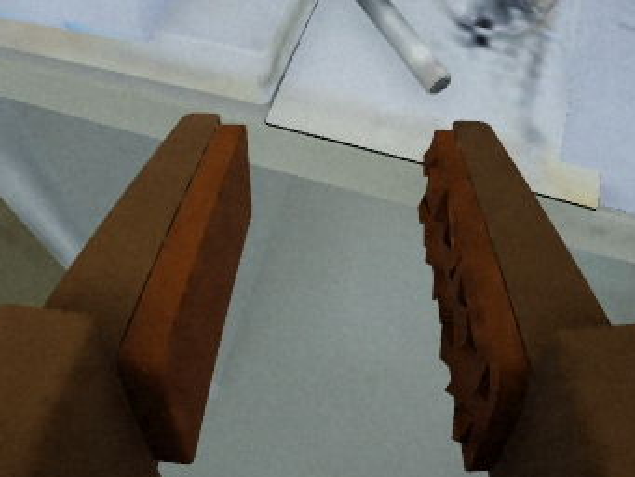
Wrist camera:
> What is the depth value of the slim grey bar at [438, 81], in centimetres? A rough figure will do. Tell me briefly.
The camera sees the slim grey bar at [438, 81] at a depth of 16cm.
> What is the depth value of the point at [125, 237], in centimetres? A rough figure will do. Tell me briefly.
The z-distance from the camera to the point at [125, 237] is 4cm.
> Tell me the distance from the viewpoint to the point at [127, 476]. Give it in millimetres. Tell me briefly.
The estimated depth of the point at [127, 476] from the camera is 35mm.
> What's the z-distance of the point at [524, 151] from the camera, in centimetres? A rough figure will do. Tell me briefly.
The estimated depth of the point at [524, 151] from the camera is 16cm.
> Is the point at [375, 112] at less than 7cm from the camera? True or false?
false
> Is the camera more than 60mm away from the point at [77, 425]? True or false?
false
